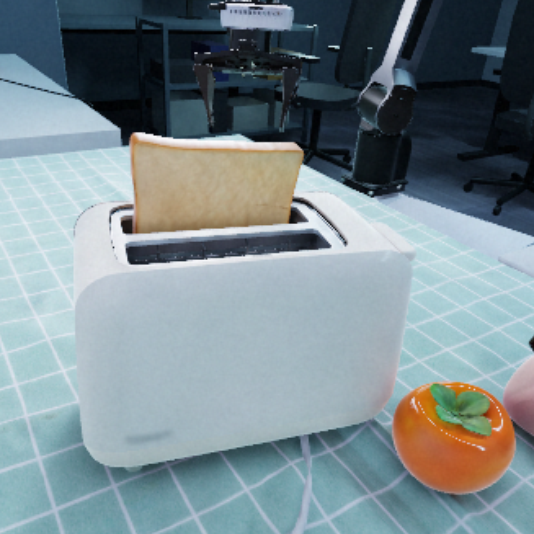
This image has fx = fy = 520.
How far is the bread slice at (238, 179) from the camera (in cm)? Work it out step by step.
Physical size ≈ 10.9 cm
Edge pixels: (132, 183), (298, 177)
Apparent size = √((298 - 132)² + (183 - 177)²) = 166 px
Depth = focal length × physical size / apparent size = 520 × 10.9 / 166 = 34.1 cm
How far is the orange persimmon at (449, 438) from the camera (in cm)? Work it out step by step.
Physical size ≈ 7.9 cm
Edge pixels: (393, 438), (514, 438)
Apparent size = 514 - 393 = 121 px
Depth = focal length × physical size / apparent size = 520 × 7.9 / 121 = 34.0 cm
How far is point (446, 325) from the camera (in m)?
0.556
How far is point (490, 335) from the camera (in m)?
0.544
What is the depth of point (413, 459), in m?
0.350
